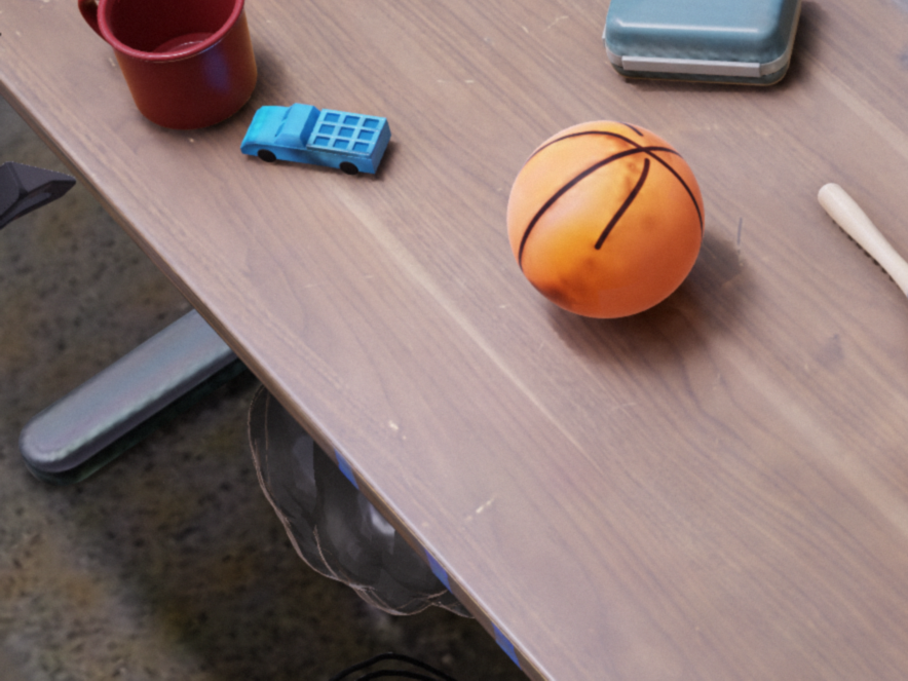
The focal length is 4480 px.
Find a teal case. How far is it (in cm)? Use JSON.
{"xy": [742, 9], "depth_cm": 276.3}
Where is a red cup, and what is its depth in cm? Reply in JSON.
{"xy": [178, 78], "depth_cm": 277.8}
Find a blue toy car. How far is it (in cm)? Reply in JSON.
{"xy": [338, 136], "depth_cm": 277.6}
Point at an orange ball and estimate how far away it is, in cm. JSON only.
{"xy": [612, 223], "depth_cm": 259.9}
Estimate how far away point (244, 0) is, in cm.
289.1
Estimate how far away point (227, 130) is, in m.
2.82
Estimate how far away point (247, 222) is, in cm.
277.0
